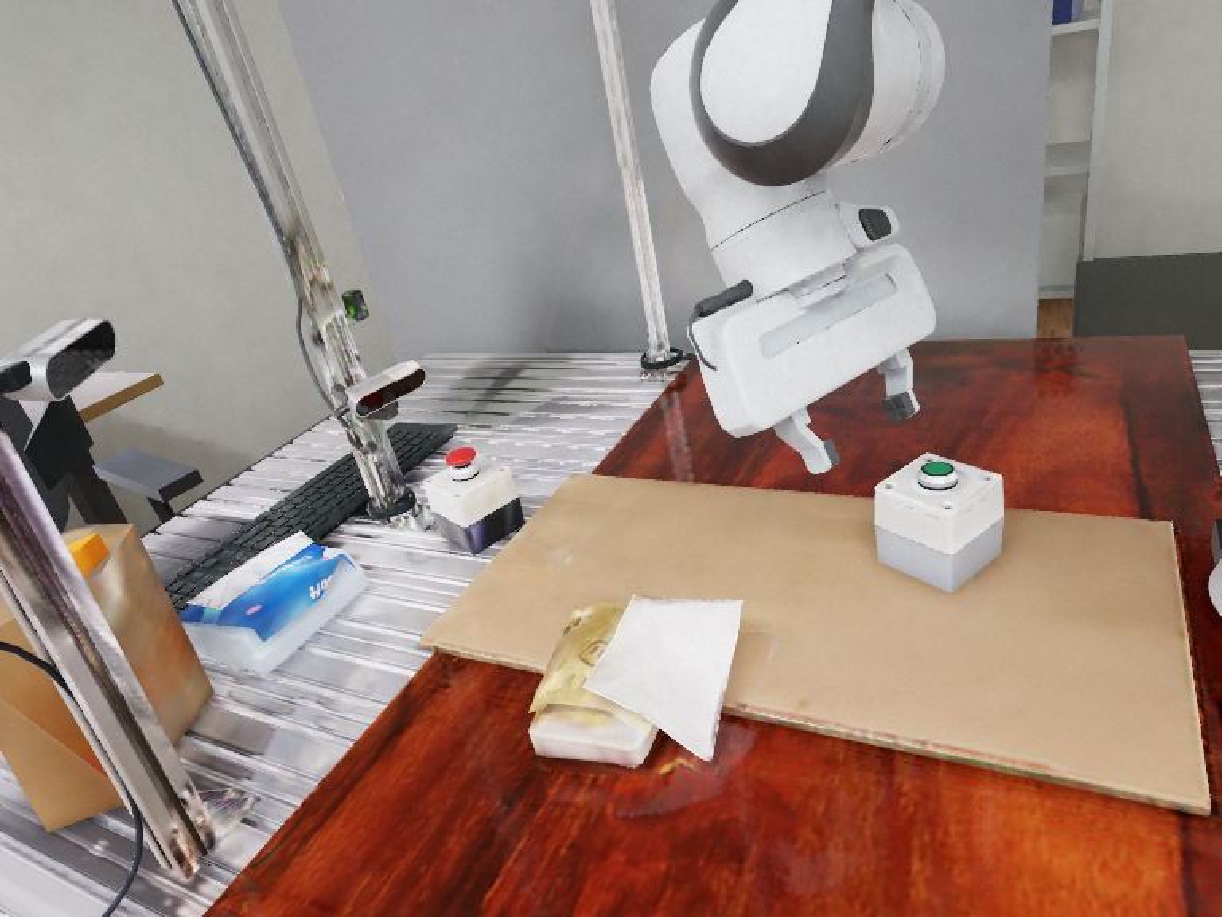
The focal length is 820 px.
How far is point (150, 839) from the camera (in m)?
0.552
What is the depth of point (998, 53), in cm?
91.3
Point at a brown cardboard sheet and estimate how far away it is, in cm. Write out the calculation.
Location: (812, 640)
Edges: (522, 527), (1191, 669)
Size in pixels = √((1191 − 522)² + (669 − 527)²) = 684 px
Physical size ≈ 56.7 cm
Depth = focal length × physical size / size in pixels = 820 × 56.7 / 684 = 68.0 cm
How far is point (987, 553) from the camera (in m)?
0.655
